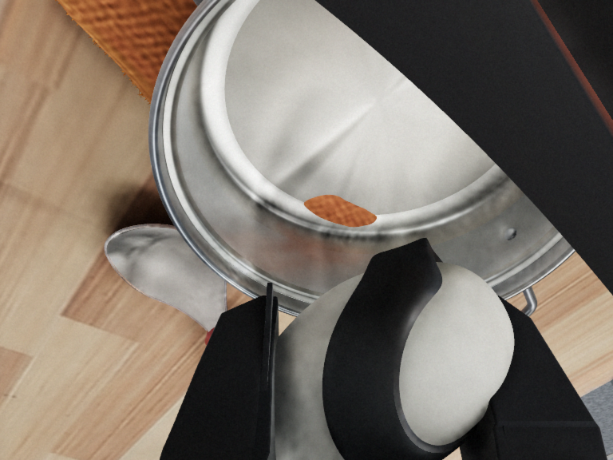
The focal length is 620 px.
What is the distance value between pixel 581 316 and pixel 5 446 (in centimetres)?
25.9

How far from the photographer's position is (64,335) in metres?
0.23

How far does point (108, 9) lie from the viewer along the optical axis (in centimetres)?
13.7

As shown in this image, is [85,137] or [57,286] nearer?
[85,137]

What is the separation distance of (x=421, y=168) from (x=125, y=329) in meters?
0.13

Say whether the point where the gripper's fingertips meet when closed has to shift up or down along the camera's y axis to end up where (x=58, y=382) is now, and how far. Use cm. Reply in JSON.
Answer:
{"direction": "down", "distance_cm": 4.3}

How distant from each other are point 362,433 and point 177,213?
0.221 feet

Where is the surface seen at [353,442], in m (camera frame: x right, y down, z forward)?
(0.007, 0.032, 0.094)

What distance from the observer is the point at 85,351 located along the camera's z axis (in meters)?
0.24

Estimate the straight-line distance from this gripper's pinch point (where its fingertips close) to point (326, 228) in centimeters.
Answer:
6.2

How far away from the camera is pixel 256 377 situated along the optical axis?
98 mm

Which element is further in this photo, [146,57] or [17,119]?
[17,119]

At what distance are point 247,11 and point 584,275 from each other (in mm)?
144

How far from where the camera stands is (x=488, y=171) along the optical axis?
0.547 feet

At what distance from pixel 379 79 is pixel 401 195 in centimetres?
3.7

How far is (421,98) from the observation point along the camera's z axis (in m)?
0.15

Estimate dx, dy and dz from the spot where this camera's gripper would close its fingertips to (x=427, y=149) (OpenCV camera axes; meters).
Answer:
(0.019, -0.040, 0.041)

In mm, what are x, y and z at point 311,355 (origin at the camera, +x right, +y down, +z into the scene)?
(1, 20, 100)

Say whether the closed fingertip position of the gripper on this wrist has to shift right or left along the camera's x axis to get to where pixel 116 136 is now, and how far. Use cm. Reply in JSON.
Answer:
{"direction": "left", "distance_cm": 6.5}

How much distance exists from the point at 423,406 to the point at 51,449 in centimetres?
25.5

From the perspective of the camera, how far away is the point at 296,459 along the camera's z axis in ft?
0.34

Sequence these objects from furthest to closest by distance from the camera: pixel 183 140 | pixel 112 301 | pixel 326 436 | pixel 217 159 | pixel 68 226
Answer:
pixel 112 301 → pixel 68 226 → pixel 217 159 → pixel 183 140 → pixel 326 436

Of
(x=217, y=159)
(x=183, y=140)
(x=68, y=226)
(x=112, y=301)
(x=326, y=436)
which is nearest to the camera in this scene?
(x=326, y=436)

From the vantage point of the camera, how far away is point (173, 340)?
0.23 metres

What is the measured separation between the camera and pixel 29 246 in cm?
19.9

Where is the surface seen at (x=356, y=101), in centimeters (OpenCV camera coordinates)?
(1.2, -3.1, 15.2)

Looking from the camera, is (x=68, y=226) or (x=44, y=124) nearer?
(x=44, y=124)
